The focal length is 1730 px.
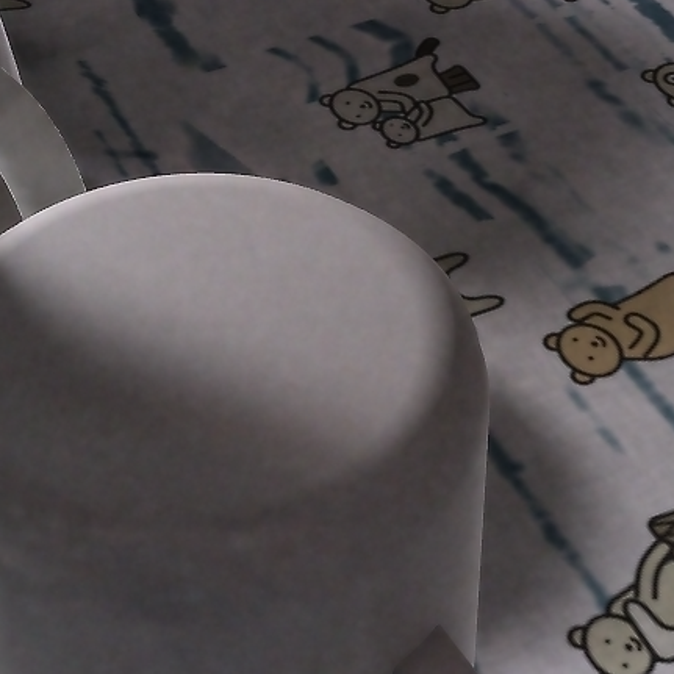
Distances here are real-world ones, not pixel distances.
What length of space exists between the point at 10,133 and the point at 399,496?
16.6 cm

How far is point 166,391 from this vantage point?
210 millimetres

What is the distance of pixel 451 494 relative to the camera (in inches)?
8.22

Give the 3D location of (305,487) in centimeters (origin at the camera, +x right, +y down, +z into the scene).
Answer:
(-0.4, 1.7, 20.0)

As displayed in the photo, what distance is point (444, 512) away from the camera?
20.8cm

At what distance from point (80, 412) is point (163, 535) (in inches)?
0.85

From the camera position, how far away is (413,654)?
8.64 inches

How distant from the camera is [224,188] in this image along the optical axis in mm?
238

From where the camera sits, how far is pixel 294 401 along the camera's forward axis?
209 mm

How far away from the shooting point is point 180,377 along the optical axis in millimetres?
212

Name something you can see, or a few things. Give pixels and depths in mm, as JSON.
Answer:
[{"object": "white mug", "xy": [213, 419], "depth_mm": 207}]

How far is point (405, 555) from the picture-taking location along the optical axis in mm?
205

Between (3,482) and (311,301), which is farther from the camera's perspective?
(311,301)

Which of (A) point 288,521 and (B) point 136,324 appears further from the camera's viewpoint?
(B) point 136,324

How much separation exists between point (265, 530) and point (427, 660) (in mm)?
37

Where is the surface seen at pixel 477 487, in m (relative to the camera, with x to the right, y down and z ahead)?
(0.018, 0.019, 0.219)

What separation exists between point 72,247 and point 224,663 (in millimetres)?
61
